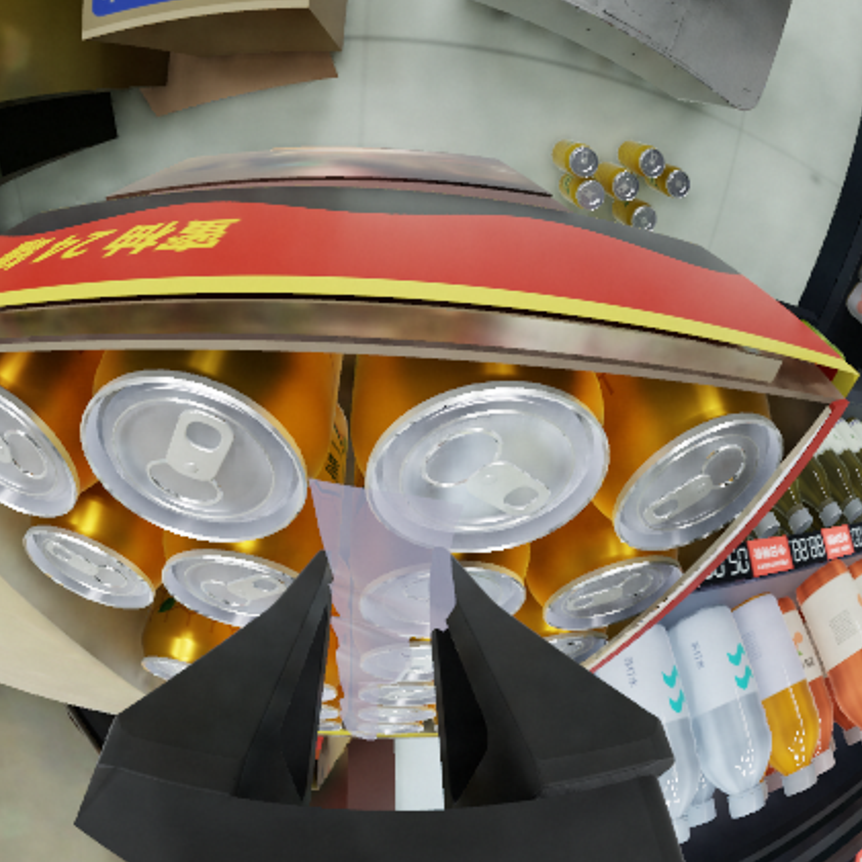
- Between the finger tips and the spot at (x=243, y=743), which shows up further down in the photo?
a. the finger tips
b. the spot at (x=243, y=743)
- b
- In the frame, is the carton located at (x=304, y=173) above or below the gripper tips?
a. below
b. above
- b
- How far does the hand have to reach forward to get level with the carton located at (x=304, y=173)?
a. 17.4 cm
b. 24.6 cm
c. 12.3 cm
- b
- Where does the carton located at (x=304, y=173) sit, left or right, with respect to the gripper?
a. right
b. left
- b
